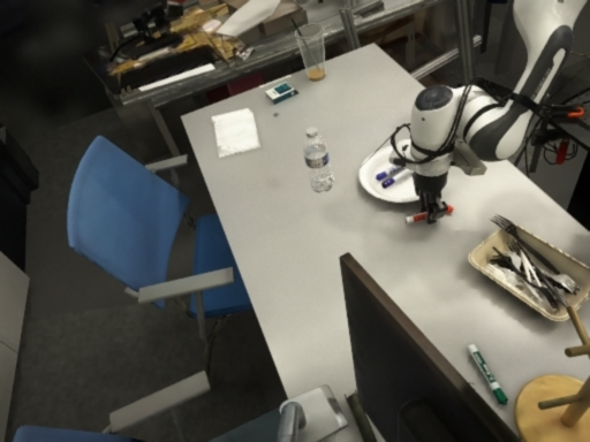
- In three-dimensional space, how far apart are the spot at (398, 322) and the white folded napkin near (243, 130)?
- 120.5 cm
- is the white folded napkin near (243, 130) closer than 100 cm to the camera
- Nope
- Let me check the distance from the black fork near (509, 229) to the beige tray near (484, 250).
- 7.2 cm
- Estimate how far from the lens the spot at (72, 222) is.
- 119.5 cm
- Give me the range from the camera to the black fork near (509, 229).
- 104.6 cm
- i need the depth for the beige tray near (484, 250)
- 104.9 cm
